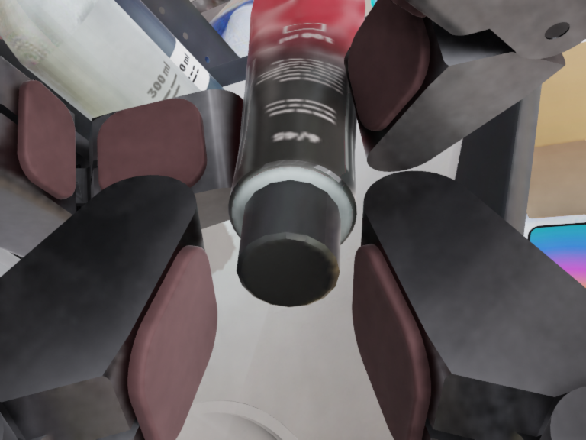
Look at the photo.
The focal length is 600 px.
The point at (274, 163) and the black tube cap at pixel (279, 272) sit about 1.0 inches from each other.
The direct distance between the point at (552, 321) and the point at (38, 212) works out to 5.0 inches.
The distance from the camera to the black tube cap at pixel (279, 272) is 4.9 inches.
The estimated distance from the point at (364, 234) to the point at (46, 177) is 3.4 inches.
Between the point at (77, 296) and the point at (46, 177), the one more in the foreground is the point at (77, 296).
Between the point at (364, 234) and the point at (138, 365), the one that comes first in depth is the point at (138, 365).
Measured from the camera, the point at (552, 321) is 3.5 inches away.
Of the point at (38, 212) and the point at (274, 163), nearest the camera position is the point at (274, 163).
